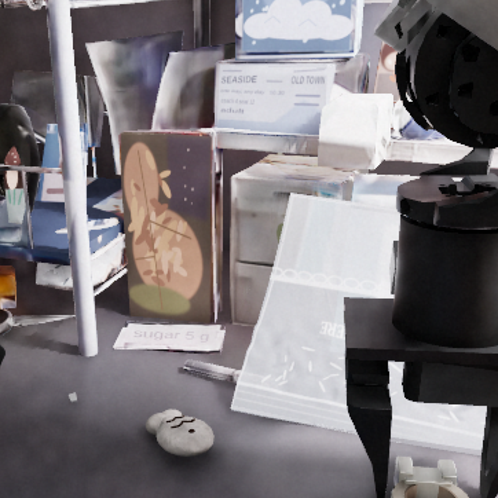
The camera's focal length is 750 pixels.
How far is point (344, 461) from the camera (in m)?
0.440
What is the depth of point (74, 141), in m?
0.511
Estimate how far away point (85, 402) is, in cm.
51.6
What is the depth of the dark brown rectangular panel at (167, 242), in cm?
61.6
